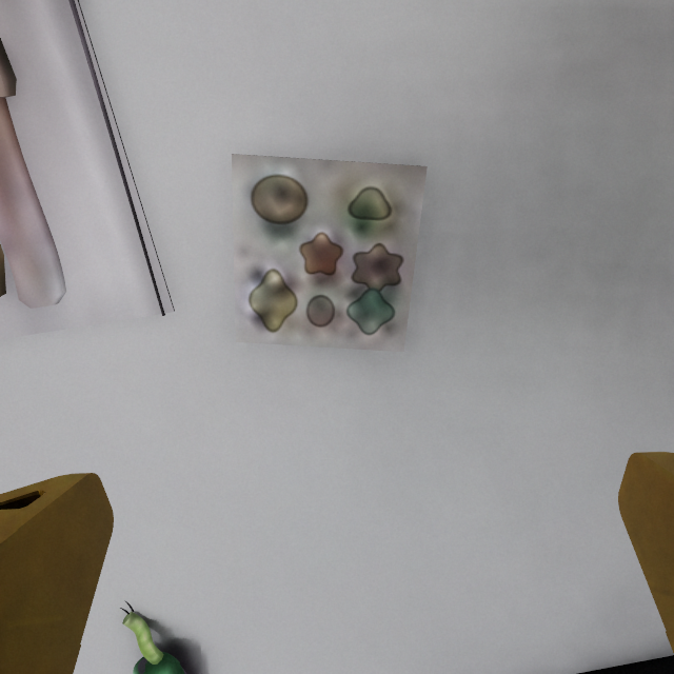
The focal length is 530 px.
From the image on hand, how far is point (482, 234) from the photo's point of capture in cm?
20.6

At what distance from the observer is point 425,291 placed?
0.708 ft

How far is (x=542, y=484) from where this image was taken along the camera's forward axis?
0.257m

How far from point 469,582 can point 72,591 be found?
0.805ft

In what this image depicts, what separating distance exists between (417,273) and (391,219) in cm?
2.5

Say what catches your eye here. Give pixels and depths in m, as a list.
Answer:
- purple eggplant toy (150, 666): 0.292 m
- sticker sheet (326, 252): 0.207 m

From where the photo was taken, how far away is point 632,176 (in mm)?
196

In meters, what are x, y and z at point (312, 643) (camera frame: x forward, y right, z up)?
(0.307, -0.014, -0.178)

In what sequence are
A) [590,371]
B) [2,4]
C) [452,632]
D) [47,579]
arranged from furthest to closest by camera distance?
[452,632], [590,371], [2,4], [47,579]

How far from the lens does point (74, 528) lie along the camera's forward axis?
0.089m

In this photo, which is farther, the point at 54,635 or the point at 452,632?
the point at 452,632

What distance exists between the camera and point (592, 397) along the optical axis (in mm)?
236

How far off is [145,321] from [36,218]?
0.183 feet

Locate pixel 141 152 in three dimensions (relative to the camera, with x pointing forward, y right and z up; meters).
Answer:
(0.194, -0.072, 0.068)

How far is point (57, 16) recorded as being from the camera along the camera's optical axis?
175mm

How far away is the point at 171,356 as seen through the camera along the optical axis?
22.9cm

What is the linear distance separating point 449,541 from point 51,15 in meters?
0.279

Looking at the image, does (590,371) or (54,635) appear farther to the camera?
(590,371)
